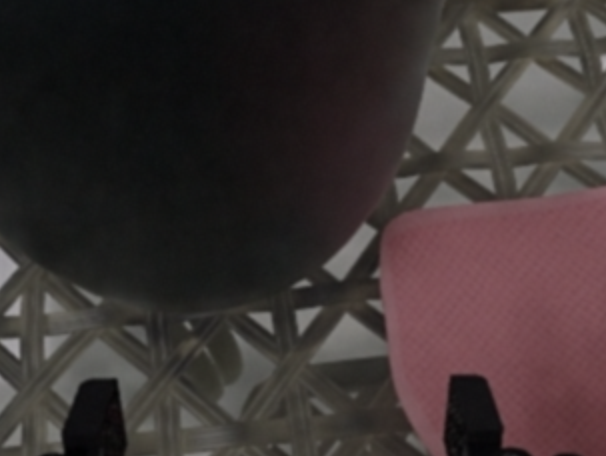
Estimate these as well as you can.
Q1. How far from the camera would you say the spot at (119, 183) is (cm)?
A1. 15.5

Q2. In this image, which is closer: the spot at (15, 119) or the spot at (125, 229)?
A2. spot at (15, 119)

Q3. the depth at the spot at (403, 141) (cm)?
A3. 21.2

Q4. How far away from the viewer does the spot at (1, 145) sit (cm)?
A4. 14.7

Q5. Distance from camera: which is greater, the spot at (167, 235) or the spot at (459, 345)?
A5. spot at (459, 345)

